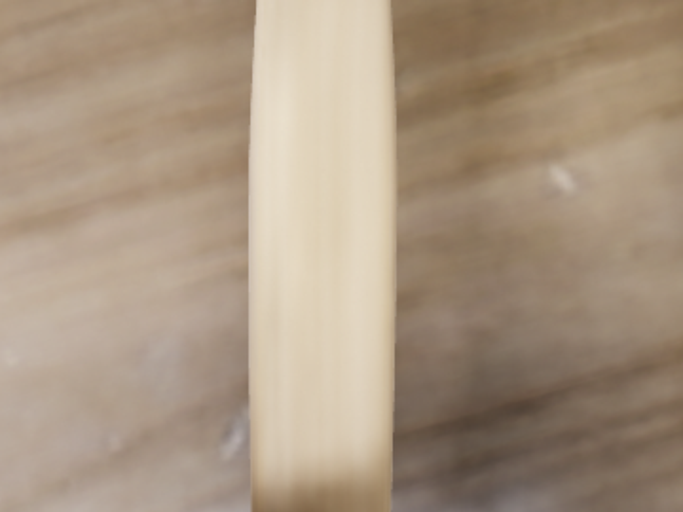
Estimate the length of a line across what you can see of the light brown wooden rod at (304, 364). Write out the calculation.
Actual size ≈ 1.4 cm
Edges: (248, 364), (394, 364)
Apparent size = 394 - 248 = 146 px
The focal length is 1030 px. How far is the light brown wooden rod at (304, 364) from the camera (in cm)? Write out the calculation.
Distance from the camera = focal length * actual size / apparent size = 1030 * 1.4 / 146 = 9.9 cm
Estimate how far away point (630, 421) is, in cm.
16.8
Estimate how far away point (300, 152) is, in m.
0.10
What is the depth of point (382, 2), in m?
0.10
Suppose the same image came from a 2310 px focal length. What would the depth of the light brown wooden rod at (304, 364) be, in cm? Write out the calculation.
Distance from the camera = focal length * actual size / apparent size = 2310 * 1.4 / 146 = 22.2 cm
